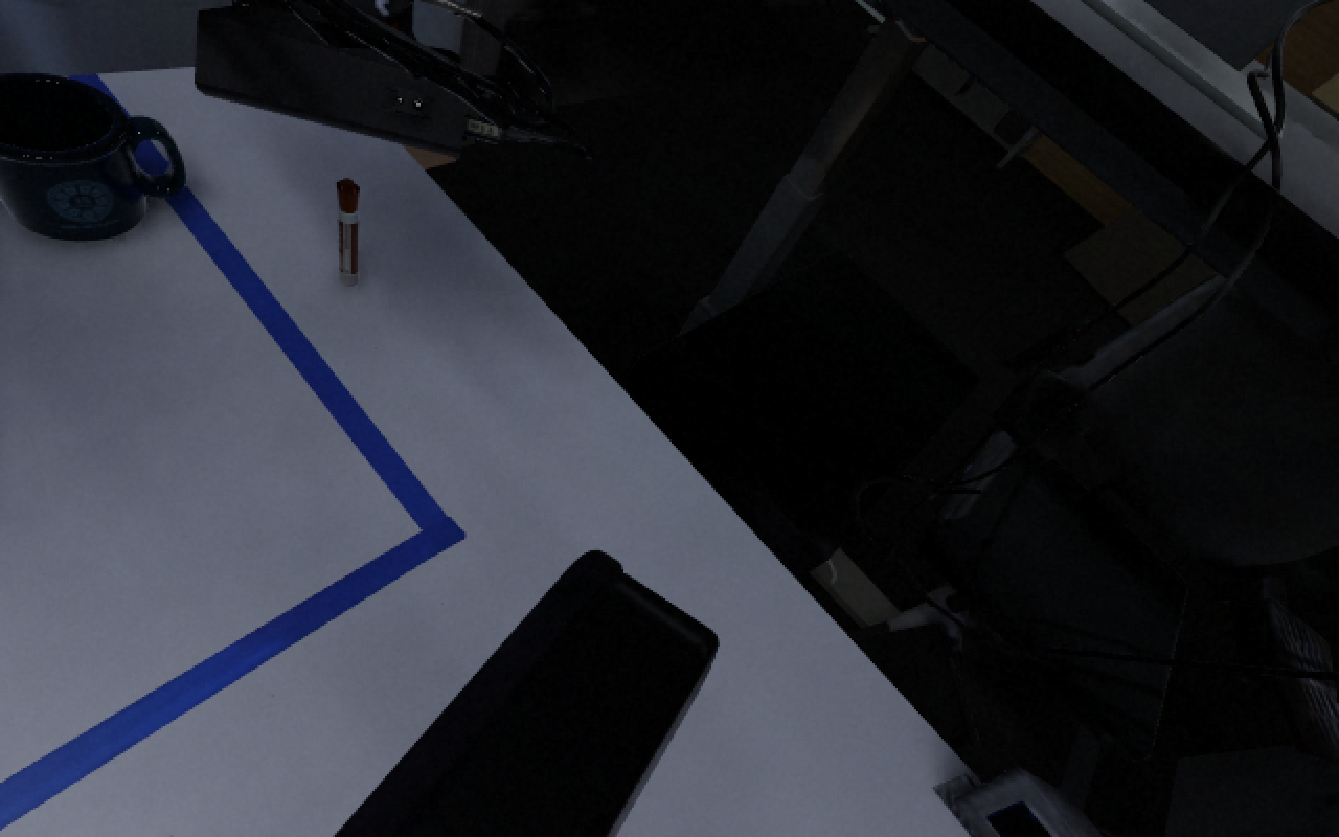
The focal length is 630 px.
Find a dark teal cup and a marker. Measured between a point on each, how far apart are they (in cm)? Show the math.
Dark teal cup: at (44, 143), depth ≈ 55.1 cm
Marker: at (350, 270), depth ≈ 61.5 cm
Offset across the image ≈ 25.3 cm
Depth offset = 61.5 - 55.1 = 6.4 cm
Distance = √(offset across the image² + depth offset²) = √(25.3² + 6.4²) = 26.1 cm
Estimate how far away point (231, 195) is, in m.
0.637
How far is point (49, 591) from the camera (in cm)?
41.4
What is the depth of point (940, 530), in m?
1.106
